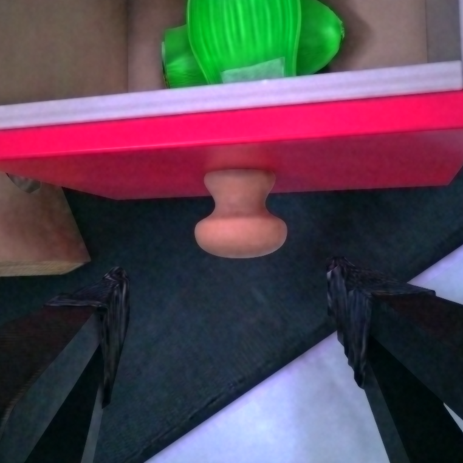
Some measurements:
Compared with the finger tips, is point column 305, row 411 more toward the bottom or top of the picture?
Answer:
bottom
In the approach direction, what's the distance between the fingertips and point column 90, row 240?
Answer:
7.8 cm
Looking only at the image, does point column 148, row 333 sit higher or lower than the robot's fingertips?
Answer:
lower
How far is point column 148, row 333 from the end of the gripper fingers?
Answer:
8.6 cm
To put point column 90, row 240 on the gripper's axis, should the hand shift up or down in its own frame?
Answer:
down
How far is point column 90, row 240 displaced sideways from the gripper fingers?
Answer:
4.8 cm left
